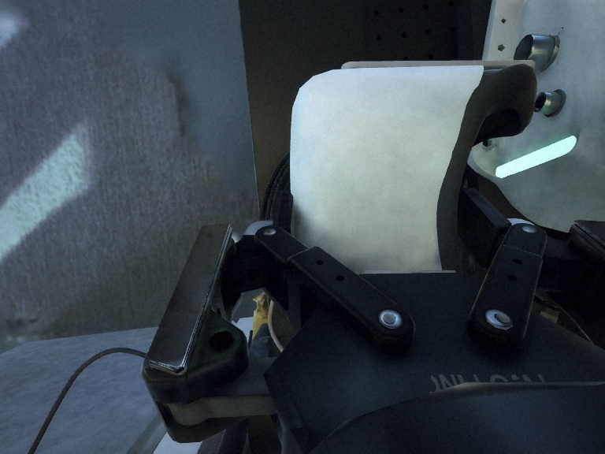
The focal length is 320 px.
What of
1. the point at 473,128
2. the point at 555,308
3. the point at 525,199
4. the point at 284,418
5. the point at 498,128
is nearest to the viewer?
the point at 284,418

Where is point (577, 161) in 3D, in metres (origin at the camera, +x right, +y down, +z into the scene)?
(0.173, -0.042, 0.201)

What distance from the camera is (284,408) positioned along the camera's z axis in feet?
0.221

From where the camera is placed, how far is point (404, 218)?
13.8 cm

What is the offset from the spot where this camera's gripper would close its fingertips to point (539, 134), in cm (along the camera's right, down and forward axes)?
(13.4, -5.0, 5.8)

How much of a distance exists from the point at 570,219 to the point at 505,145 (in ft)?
0.253

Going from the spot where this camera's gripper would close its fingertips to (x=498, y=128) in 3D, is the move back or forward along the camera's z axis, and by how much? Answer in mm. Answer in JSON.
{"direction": "forward", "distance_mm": 31}

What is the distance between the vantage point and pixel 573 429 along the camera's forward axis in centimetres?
3.7

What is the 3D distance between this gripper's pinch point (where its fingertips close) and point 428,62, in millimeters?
84

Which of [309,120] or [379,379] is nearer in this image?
[379,379]

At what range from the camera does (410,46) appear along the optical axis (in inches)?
13.16

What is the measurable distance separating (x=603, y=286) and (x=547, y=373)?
65mm

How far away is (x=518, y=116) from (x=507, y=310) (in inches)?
6.08

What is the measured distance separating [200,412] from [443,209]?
4.68 inches

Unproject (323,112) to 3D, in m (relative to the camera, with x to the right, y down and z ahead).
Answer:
(0.009, -0.051, 0.142)

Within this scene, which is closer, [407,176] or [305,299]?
[305,299]

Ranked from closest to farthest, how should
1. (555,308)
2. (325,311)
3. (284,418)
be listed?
(284,418)
(325,311)
(555,308)

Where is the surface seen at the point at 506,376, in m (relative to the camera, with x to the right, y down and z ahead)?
(0.045, 0.033, 0.070)

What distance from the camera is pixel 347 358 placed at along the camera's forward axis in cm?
7.5

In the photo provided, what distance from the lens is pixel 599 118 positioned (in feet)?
0.618

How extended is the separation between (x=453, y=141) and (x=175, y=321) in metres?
0.132

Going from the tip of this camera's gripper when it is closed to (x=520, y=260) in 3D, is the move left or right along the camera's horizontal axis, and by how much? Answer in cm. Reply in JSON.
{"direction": "right", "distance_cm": 2.8}

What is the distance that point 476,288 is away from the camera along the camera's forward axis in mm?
94

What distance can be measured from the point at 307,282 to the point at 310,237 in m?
0.049

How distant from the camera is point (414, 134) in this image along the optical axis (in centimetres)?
13.9

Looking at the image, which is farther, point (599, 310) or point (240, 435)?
point (240, 435)

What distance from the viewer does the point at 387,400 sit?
0.066 m
